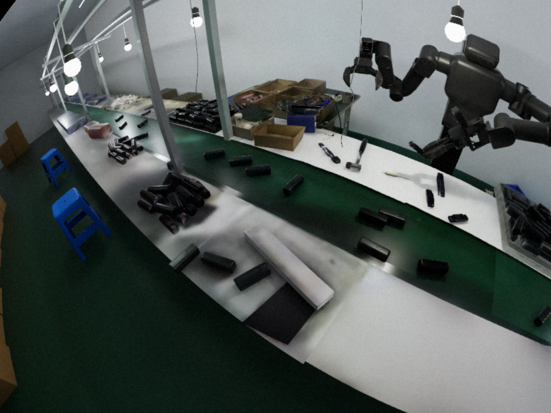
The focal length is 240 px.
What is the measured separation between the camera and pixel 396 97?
105.5 centimetres

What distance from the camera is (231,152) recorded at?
1.092m

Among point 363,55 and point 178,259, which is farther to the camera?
point 363,55

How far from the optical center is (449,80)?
0.739 metres

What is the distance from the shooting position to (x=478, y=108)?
714 millimetres

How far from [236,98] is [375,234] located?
1237 mm

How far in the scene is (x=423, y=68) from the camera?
2.557 feet

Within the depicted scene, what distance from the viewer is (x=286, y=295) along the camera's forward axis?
558 mm

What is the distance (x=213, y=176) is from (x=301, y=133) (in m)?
0.444

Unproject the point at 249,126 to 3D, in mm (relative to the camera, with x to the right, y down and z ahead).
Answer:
(-132, -397, 1146)

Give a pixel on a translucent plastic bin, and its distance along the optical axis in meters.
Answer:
(508,246), 0.548 meters

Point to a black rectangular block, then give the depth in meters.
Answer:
[437, 269], 0.545 meters

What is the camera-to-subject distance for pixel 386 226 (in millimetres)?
709

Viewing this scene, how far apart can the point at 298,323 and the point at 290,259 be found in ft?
0.542

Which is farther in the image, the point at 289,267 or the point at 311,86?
the point at 311,86

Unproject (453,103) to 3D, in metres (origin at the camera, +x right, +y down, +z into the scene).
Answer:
(0.786, -0.478, 0.798)

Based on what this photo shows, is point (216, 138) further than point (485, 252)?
Yes

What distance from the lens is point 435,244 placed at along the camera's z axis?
25.21 inches

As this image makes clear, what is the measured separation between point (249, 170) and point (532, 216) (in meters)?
1.224
